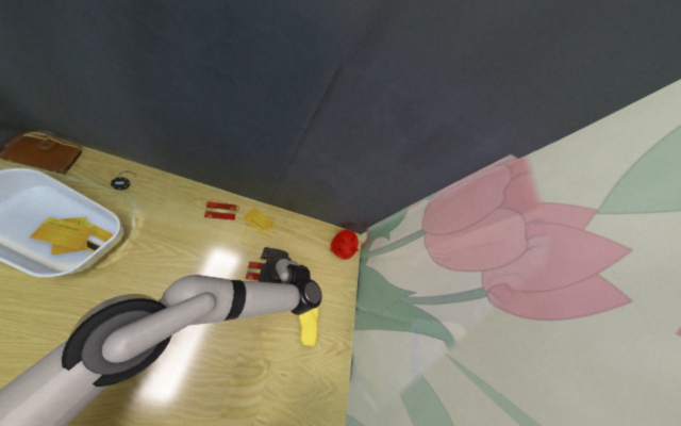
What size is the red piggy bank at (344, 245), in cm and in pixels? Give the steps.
Actual size ≈ 10.9 cm
Edges: (344, 230), (344, 259)
Size in the image = 259 - 230 = 29 px
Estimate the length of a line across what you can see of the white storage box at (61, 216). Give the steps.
Actual size ≈ 21.2 cm
Edges: (61, 183), (61, 274)
Size in the image = 274 - 183 = 91 px
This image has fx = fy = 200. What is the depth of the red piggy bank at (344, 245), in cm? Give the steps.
Depth = focal length * actual size / size in the image = 200 * 10.9 / 29 = 75.2 cm
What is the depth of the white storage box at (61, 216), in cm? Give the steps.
Depth = focal length * actual size / size in the image = 200 * 21.2 / 91 = 46.6 cm
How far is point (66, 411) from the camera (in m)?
0.199
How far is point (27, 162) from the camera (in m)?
0.494
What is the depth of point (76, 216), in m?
0.510
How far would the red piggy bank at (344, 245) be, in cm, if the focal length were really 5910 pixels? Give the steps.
Depth = focal length * actual size / size in the image = 5910 * 10.9 / 29 = 2221.3 cm
